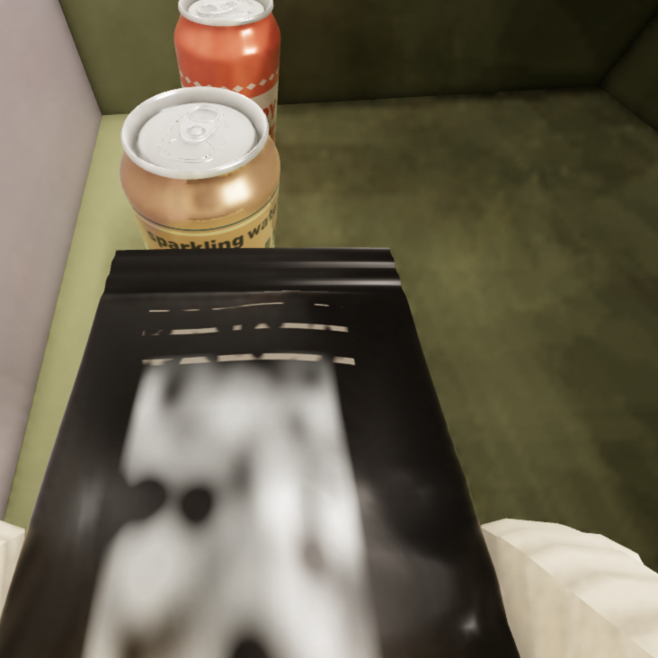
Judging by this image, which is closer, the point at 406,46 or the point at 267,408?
the point at 267,408

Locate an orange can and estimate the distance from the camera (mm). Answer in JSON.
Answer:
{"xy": [205, 200], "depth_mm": 109}

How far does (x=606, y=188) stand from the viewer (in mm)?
320

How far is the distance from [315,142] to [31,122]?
0.706ft

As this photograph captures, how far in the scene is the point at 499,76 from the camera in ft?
1.154

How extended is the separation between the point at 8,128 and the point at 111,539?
0.687 feet

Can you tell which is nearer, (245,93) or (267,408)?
(267,408)

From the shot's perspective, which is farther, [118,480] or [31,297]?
[31,297]

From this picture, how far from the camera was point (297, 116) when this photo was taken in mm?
303

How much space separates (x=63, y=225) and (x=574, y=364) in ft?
1.055

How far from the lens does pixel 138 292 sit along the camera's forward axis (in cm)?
7.2

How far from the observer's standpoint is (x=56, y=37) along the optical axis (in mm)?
176

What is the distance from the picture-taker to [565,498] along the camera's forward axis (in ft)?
0.688

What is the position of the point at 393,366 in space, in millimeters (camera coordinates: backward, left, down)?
(-68, -9, 4)

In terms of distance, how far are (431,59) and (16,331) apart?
1.285 ft

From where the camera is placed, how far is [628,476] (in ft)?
0.724

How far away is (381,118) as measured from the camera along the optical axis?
32.0cm

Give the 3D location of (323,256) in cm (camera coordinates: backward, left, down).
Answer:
(-8.5, 0.3, -1.9)
